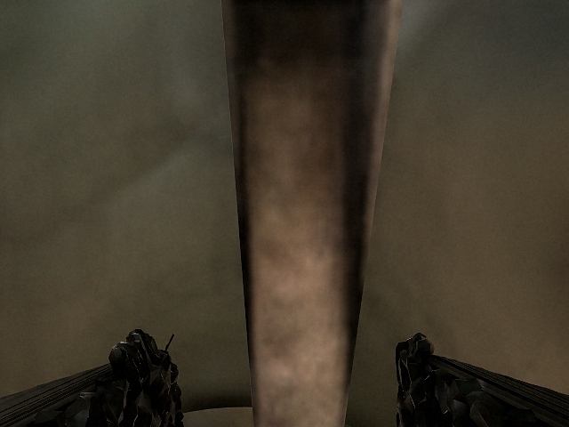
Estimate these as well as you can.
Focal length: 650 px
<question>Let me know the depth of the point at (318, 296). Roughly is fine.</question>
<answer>7 centimetres</answer>
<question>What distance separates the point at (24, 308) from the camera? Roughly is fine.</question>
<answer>20 centimetres</answer>
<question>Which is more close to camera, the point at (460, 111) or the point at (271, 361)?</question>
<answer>The point at (271, 361)</answer>
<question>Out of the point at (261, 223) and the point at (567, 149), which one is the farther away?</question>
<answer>The point at (567, 149)</answer>
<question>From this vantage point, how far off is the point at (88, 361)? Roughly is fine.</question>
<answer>20 centimetres</answer>
